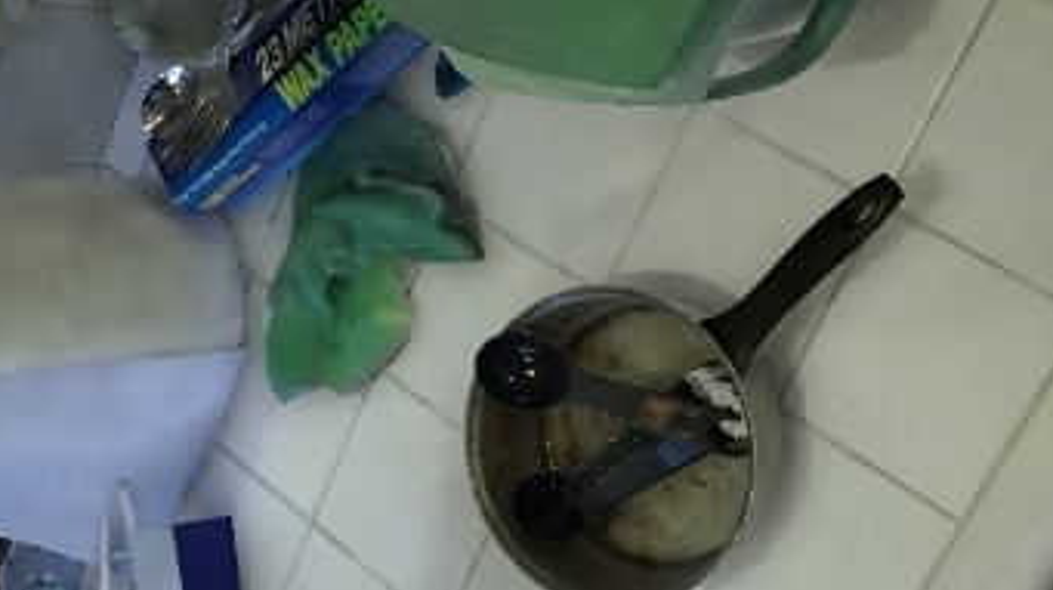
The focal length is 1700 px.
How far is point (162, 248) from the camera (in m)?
1.012
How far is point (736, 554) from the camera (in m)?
0.859
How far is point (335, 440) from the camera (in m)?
1.023
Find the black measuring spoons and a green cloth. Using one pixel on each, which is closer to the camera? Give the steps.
Black measuring spoons: pixel (668, 418), depth: about 83.8 cm
Green cloth: pixel (347, 295), depth: about 99.0 cm
Compare the depths: 83.8 < 99.0
Closer to the camera: black measuring spoons
